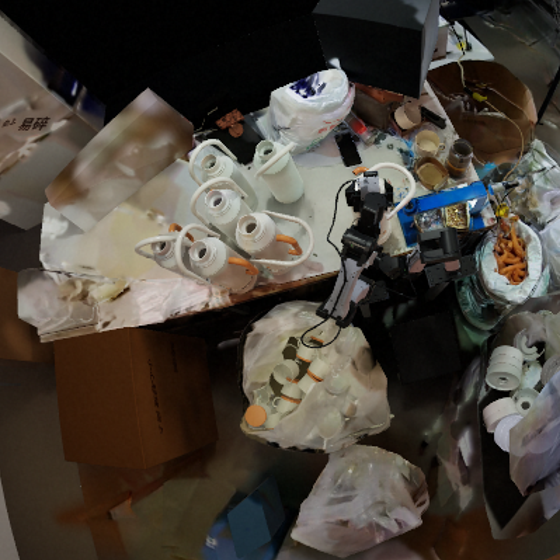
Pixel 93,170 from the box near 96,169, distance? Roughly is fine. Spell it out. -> two centimetres
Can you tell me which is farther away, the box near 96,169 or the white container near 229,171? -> the box
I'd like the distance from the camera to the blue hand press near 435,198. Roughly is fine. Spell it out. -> one hundred twenty-one centimetres
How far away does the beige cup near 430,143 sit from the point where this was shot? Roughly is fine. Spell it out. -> one hundred forty-four centimetres
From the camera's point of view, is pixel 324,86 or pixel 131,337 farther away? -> pixel 131,337
